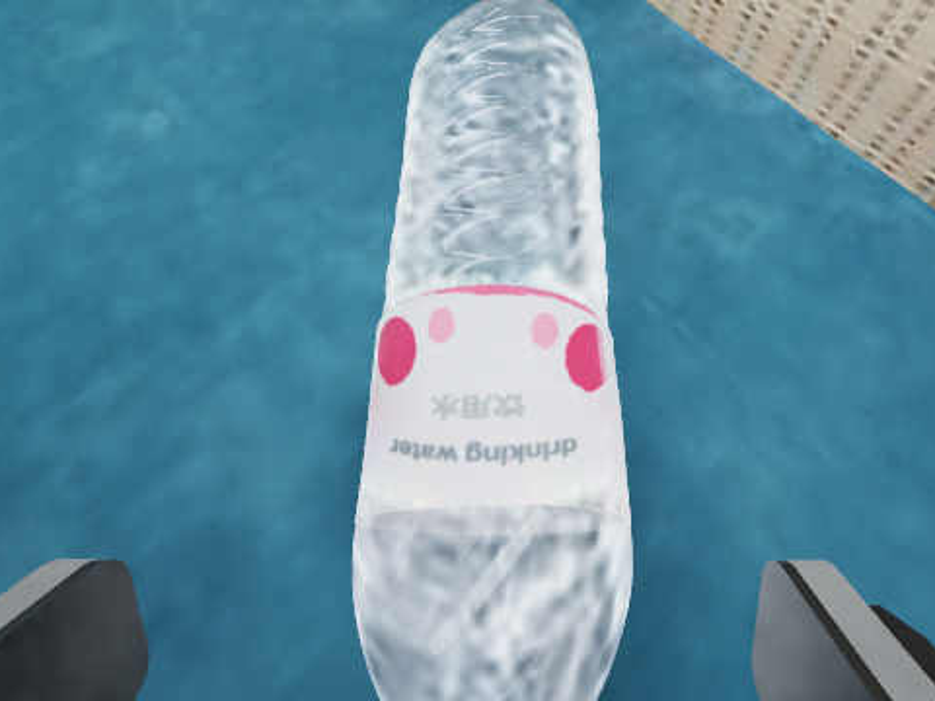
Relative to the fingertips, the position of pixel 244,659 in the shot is lower.
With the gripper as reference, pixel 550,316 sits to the right.
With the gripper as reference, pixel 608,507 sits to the right.
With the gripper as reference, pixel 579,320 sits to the right.
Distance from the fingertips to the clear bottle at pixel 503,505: 1.8 centimeters.
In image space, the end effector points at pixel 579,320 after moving up.
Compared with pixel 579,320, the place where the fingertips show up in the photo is lower.
